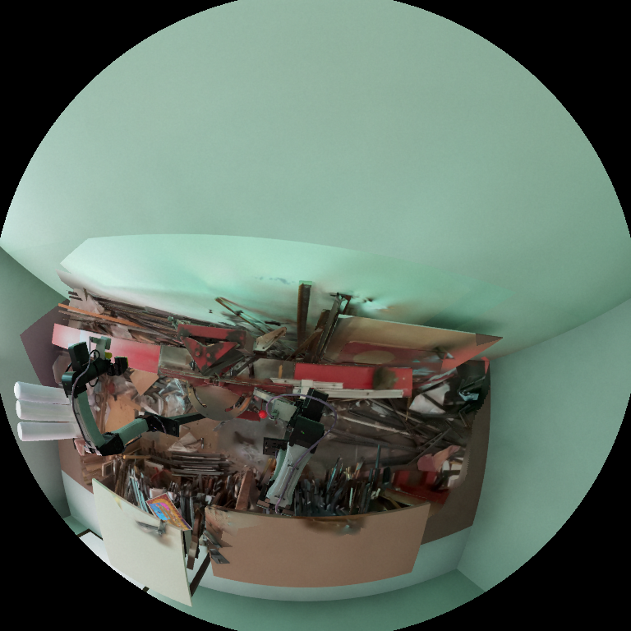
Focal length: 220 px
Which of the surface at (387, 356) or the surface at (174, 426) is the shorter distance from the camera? the surface at (174, 426)
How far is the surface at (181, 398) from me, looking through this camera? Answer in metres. 1.60 m
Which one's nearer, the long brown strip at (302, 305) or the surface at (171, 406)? the long brown strip at (302, 305)
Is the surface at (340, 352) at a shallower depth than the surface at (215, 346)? no
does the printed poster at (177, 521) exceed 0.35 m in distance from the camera yes
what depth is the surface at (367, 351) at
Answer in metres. 1.20 m
